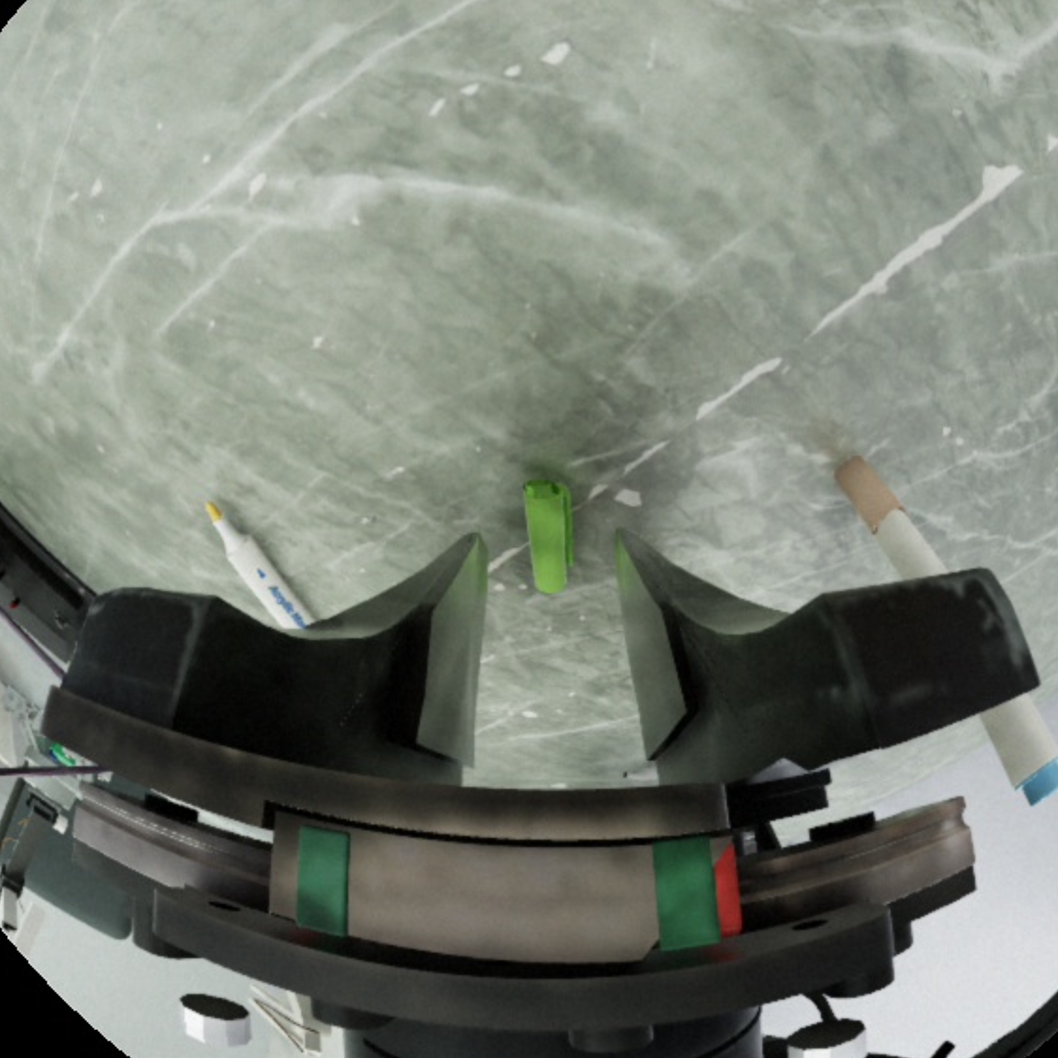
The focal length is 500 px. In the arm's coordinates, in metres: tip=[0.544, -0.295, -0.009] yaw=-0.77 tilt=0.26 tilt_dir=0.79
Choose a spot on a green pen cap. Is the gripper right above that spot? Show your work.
Green pen cap: at (552, 514)
Where the gripper would land: (548, 512)
Gap right in the image ≈ 0.001 m
Gap up in the image ≈ -0.001 m
Image right, in the arm's axes = (cos(yaw), sin(yaw)) = (cos(-0.77), sin(-0.77)) = (0.718, -0.696)
Image up, in the arm's axes = (-sin(yaw), cos(yaw)) = (0.696, 0.718)
Move = gap right × image right + gap up × image up = 0.001 × (0.718, -0.696) + (-0.001) × (0.696, 0.718) = (0.000, -0.001) m
New position = tip + move = (0.544, -0.295) + (0.000, -0.001) = (0.544, -0.296) m
Distance to move = √(0.000² + (-0.001)²) = 0.001 m
Lined up (within 0.02 m)? 0.001 < 0.02, so yes
